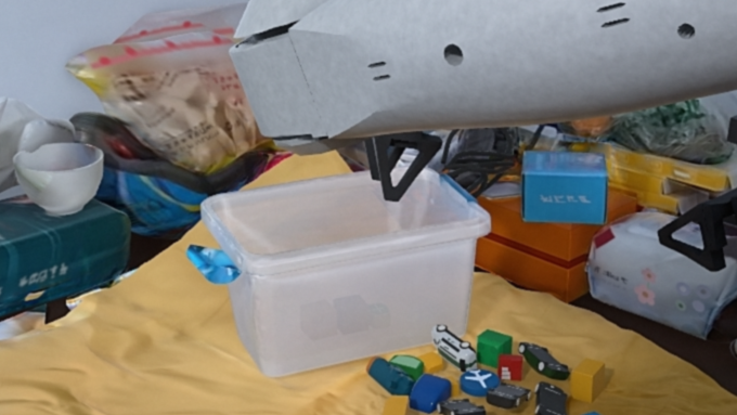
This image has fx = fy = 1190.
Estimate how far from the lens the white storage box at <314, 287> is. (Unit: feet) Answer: 3.8
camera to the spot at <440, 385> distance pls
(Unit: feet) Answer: 3.7
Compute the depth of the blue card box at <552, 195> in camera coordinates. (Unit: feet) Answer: 4.4
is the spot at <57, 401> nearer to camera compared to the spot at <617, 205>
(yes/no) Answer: yes
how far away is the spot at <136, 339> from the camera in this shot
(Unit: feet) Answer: 4.1
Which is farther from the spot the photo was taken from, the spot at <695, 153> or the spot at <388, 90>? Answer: spot at <695, 153>
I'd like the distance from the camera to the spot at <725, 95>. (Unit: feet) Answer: 4.6
